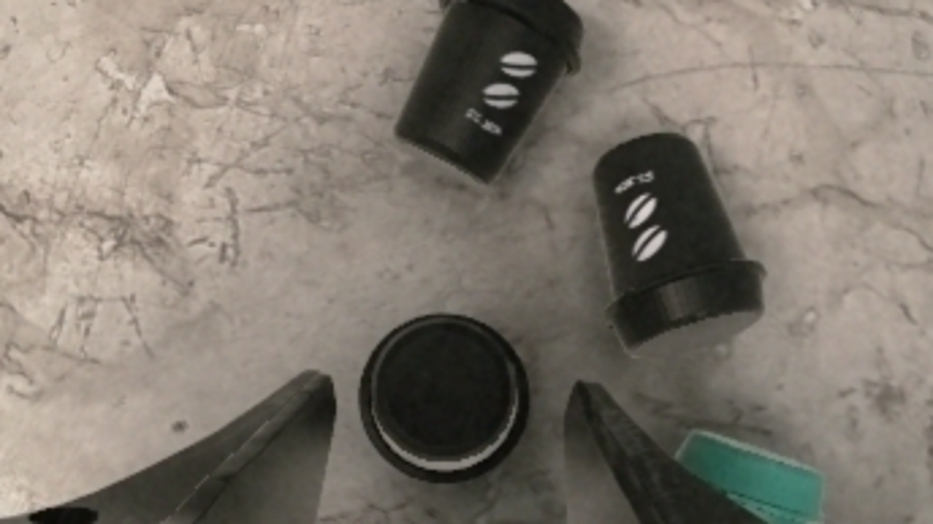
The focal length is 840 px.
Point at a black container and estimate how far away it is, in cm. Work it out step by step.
Location: (448, 408)
Opposite edges: (444, 317), (444, 469)
Size in pixels = 469 − 317 = 152 px
True size ≈ 2.7 cm
Distance from the camera = focal length × true size ÷ size in pixels = 840 × 2.7 ÷ 152 = 14.9 cm
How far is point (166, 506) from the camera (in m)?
0.08
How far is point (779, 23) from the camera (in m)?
0.21
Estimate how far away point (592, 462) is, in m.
0.12
